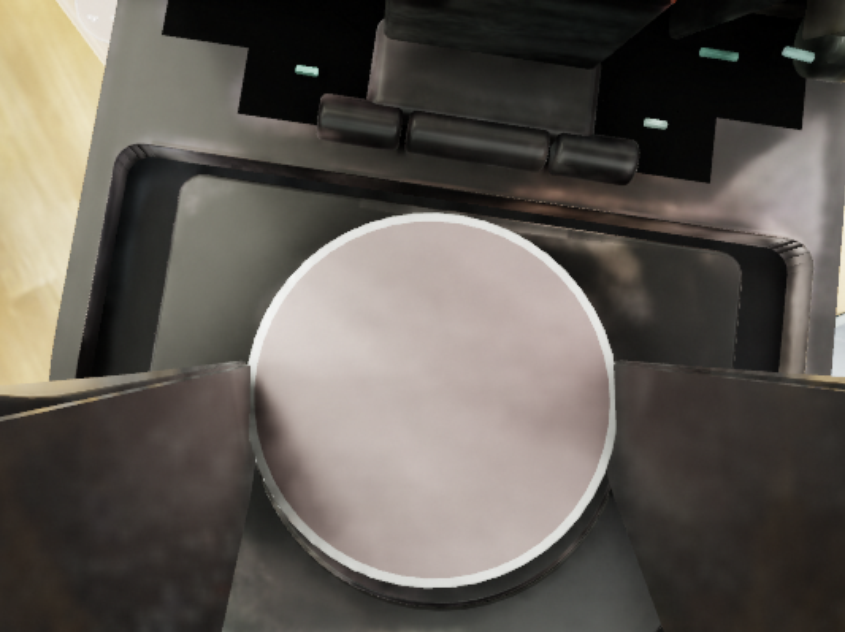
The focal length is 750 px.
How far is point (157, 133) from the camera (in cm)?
11.9
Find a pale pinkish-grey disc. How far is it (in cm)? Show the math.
Position in the image: (455, 399)
Opposite edges: (432, 214), (432, 587)
Apparent size = 587 − 214 = 373 px
True size ≈ 5.0 cm
Distance from the camera = focal length × true size ÷ apparent size = 750 × 5.0 ÷ 373 = 10.1 cm
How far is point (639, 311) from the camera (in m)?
0.119
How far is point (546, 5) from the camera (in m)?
0.093
